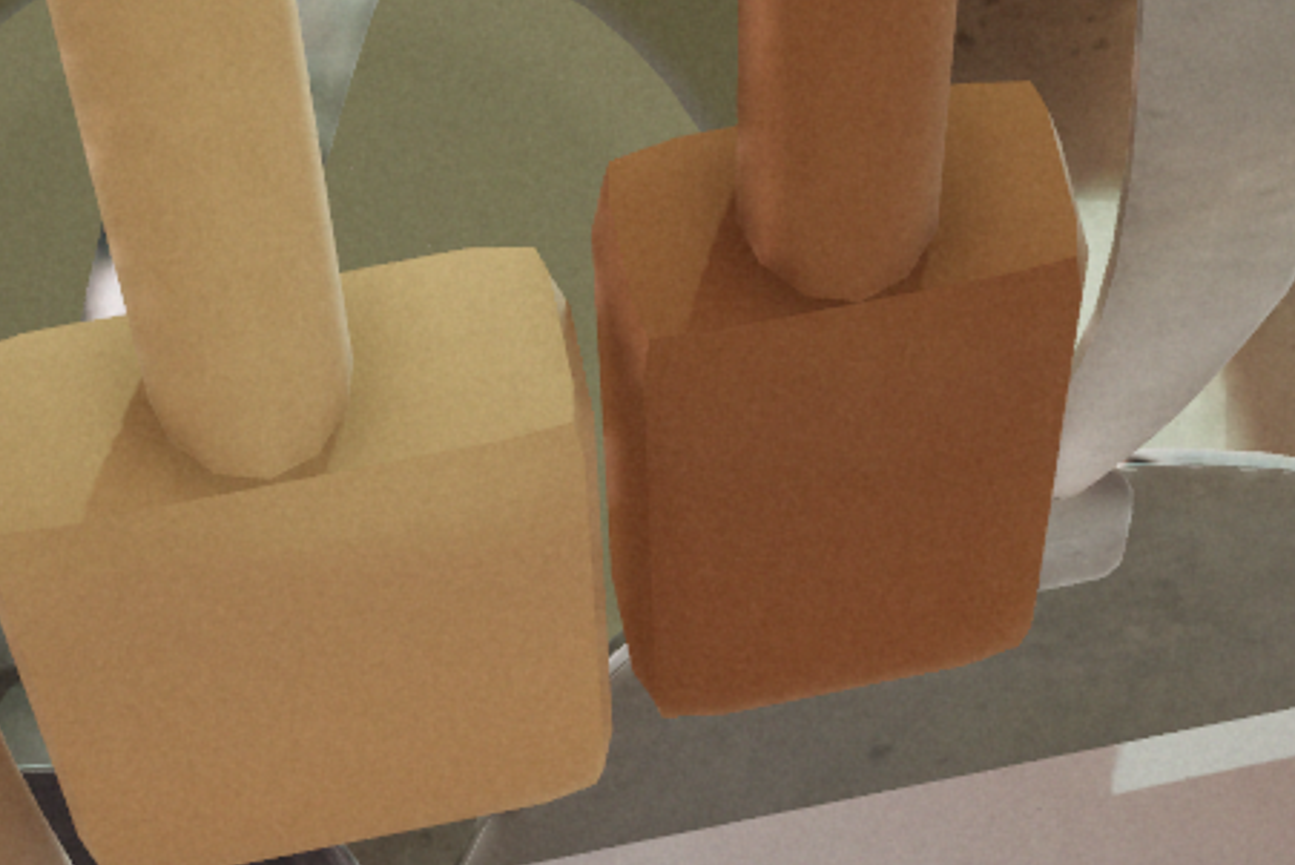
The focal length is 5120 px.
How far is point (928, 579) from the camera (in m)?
0.45
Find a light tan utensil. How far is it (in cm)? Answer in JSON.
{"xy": [297, 478], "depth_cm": 39.2}
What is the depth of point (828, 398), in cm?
40.5
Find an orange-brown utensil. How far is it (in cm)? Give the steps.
Location: (862, 400)
Endpoints: (592, 235), (1076, 206)
Size in pixels = sqrt((1076 - 592)^2 + (235 - 206)^2) = 485 px
Actual size ≈ 3.8 cm
Distance = focal length * actual size / size in pixels = 5120 * 3.8 / 485 = 40.1 cm
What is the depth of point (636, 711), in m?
0.63
